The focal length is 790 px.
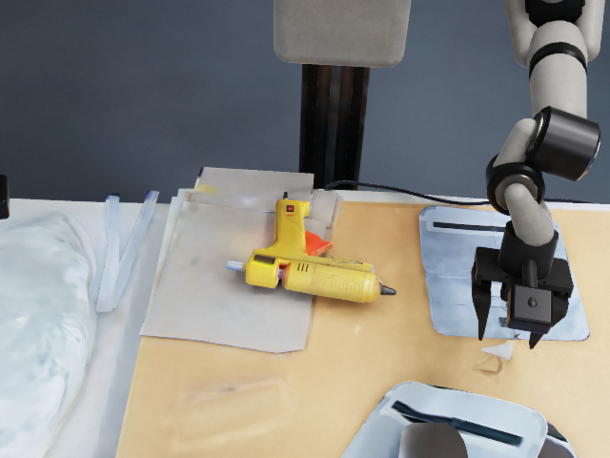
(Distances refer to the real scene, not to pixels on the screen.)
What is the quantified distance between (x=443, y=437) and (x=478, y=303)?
152 millimetres

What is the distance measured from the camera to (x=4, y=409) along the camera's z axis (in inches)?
34.11

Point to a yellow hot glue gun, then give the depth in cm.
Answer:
[315, 274], 97.0 cm

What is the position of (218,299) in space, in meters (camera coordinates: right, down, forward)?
(-0.108, 0.088, 0.991)

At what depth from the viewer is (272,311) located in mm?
979

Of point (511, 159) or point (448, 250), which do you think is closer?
point (511, 159)

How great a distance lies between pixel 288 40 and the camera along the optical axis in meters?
0.998

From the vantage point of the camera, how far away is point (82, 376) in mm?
956

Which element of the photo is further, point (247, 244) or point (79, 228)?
point (79, 228)

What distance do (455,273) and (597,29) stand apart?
345mm

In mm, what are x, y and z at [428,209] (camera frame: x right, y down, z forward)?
(175, -28, 1119)

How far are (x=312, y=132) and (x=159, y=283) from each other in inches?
14.84

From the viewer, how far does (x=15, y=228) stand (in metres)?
1.123

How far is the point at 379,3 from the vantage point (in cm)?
95.6

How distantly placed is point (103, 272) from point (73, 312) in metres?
0.108

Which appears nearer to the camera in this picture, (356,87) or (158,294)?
(158,294)

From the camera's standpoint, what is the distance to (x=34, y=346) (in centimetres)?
90.3

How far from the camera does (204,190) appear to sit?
1.139m
